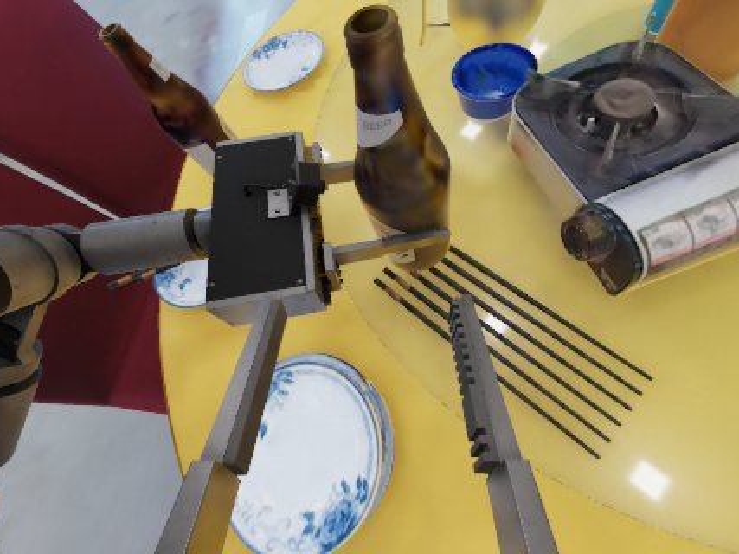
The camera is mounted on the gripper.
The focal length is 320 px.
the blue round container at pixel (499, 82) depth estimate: 44 cm.
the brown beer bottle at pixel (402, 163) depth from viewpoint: 20 cm.
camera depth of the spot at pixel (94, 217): 77 cm.
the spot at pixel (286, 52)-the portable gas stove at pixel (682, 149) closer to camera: The portable gas stove at pixel (682, 149).
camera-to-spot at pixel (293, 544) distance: 28 cm.
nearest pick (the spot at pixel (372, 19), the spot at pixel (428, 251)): The spot at pixel (372, 19).
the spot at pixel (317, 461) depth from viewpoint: 31 cm.
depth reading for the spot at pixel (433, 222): 25 cm.
